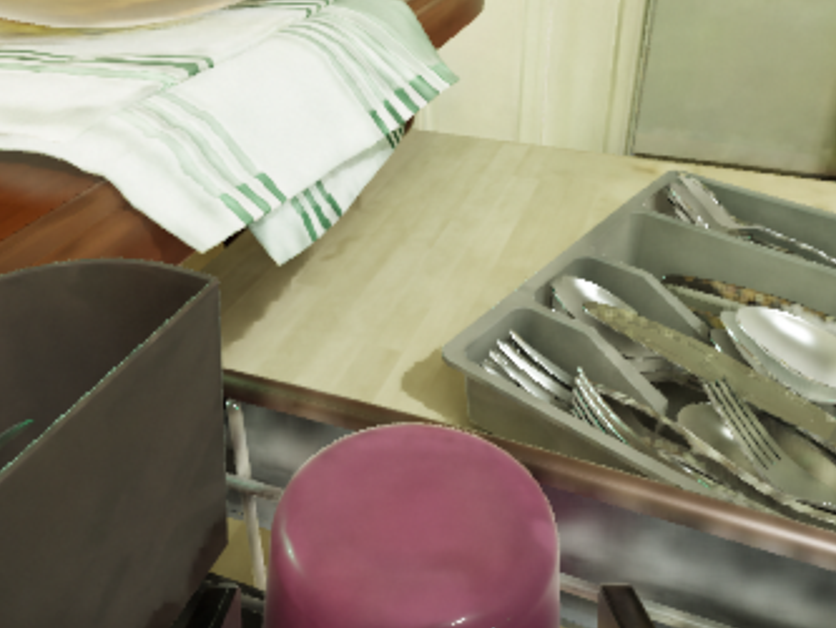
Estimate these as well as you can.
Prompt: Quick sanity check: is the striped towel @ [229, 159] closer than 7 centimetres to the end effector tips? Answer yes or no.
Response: no

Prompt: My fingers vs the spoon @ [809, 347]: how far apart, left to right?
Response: right: 19.8 centimetres

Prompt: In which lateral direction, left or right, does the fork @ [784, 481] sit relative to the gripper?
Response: right

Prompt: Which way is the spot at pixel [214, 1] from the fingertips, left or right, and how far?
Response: left: 10.0 centimetres

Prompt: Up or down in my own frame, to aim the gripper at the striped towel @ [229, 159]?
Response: up

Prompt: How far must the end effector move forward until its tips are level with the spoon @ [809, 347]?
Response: around 19.9 centimetres

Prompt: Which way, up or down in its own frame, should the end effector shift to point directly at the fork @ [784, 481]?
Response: down

